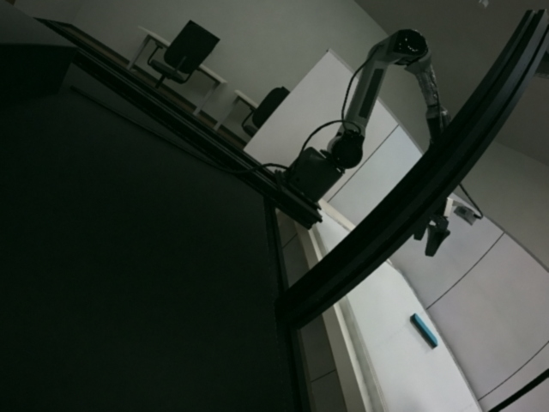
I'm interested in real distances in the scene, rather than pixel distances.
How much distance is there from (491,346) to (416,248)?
1.756ft

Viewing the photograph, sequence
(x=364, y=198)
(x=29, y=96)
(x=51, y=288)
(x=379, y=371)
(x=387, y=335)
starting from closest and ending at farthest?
(x=51, y=288) → (x=29, y=96) → (x=379, y=371) → (x=387, y=335) → (x=364, y=198)

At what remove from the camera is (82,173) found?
17.5 centimetres

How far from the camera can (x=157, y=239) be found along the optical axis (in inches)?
7.62

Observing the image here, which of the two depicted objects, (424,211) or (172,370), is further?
(424,211)

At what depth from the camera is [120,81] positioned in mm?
341

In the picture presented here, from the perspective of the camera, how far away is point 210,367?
134 millimetres

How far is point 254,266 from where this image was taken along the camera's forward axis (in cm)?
26.6

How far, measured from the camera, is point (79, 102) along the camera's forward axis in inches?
9.47

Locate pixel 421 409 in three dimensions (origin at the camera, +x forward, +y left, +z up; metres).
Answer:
(0.227, -0.216, -0.299)

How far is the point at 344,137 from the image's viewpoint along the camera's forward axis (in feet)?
1.45

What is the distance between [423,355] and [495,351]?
365 millimetres

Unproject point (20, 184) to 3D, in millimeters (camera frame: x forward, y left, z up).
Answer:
(112, 189, 16)

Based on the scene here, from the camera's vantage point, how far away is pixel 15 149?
0.12 meters

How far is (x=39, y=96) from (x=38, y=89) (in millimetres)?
13

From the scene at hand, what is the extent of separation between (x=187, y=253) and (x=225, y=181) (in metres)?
0.20

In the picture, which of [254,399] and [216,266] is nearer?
[254,399]
